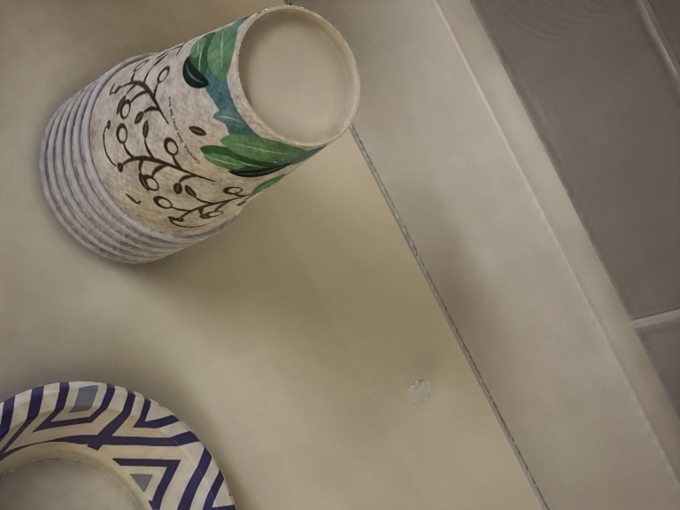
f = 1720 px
**Question:** Quick check: the stacked cup at [157, 138] wider than 5 cm? Reply YES or NO.
**Answer:** YES.

